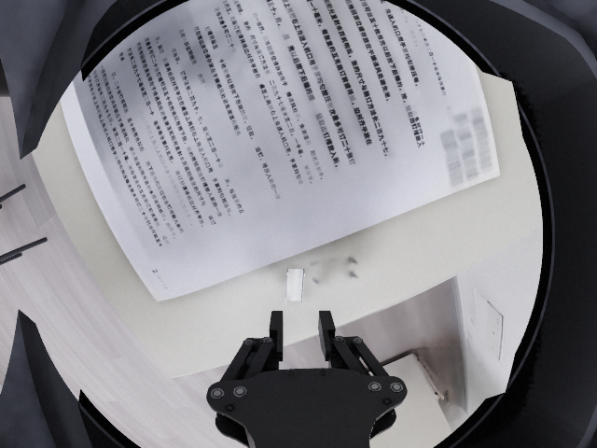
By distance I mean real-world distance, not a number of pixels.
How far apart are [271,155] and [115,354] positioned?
1535mm

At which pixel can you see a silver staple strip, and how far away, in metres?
(298, 276), 0.208 metres

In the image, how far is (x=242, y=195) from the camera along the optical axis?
18.2 centimetres

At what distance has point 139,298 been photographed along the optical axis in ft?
0.69

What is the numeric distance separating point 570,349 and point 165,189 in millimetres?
198

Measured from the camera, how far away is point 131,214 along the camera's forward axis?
180mm

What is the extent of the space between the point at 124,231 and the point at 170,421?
181.5 cm

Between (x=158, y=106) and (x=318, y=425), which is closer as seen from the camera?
(x=318, y=425)

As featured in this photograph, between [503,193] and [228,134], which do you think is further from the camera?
[503,193]

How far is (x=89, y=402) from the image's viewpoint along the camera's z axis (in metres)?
0.01

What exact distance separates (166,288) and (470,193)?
0.25 m

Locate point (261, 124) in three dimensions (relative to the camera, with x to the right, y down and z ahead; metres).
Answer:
(-0.023, -0.061, 0.169)

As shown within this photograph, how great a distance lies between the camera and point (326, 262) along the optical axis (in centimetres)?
20.7

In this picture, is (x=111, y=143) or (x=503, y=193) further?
(x=503, y=193)

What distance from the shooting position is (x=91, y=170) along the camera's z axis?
16.7cm

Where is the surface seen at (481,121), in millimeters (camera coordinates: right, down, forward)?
(135, -75, 173)

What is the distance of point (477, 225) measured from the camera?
0.20 meters

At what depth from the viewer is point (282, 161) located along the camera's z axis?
17.7 cm
